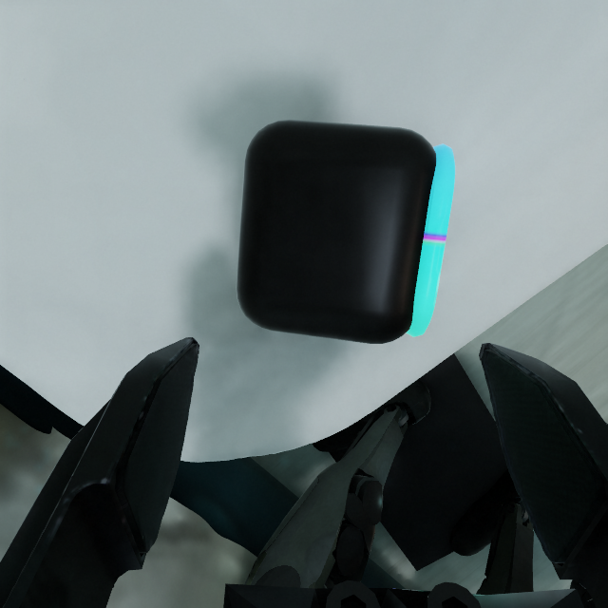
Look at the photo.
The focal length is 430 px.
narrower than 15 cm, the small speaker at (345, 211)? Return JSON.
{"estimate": true}

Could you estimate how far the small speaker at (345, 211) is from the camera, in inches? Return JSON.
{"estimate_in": 6}

